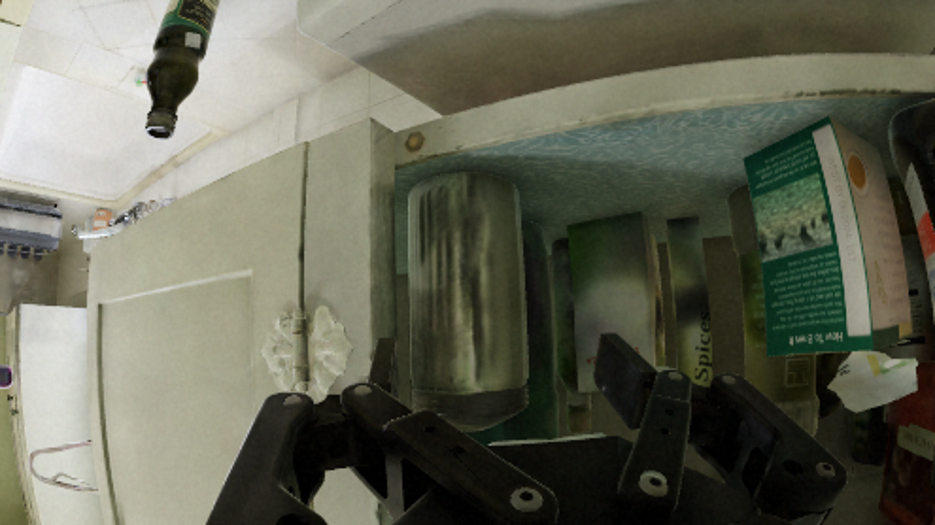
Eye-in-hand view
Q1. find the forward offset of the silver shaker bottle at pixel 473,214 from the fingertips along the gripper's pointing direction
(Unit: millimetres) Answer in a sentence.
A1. The approach-axis offset between the TCP and the silver shaker bottle at pixel 473,214 is 74 mm.

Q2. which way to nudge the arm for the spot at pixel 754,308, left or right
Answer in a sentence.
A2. In the photo, the spot at pixel 754,308 is found to the right of the gripper.

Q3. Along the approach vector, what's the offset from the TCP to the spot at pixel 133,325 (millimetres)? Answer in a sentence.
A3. The spot at pixel 133,325 lies ahead of the gripper tips, along the gripper axis, by 170 mm.

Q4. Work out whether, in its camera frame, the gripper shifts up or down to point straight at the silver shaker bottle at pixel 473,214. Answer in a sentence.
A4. In this camera frame, the fingers aim at the silver shaker bottle at pixel 473,214 once they move up.

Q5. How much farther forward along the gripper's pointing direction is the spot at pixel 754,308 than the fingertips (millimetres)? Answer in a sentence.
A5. The remaining forward travel before the fingers are even with the spot at pixel 754,308 is 52 mm.

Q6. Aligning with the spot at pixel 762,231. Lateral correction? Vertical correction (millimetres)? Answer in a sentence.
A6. To center the spot at pixel 762,231 on the tool axis, the gripper moves 155 mm to the right and 48 mm up.

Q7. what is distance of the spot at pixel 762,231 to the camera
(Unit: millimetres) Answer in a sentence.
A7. The distance between the lens and the spot at pixel 762,231 is 184 mm.

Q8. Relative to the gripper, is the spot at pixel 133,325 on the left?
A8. yes

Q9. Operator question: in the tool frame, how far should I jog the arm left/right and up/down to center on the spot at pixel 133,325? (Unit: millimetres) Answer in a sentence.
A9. The sideways and vertical offset from the gripper's axis to the spot at pixel 133,325 is 301 mm to the left and 60 mm down.

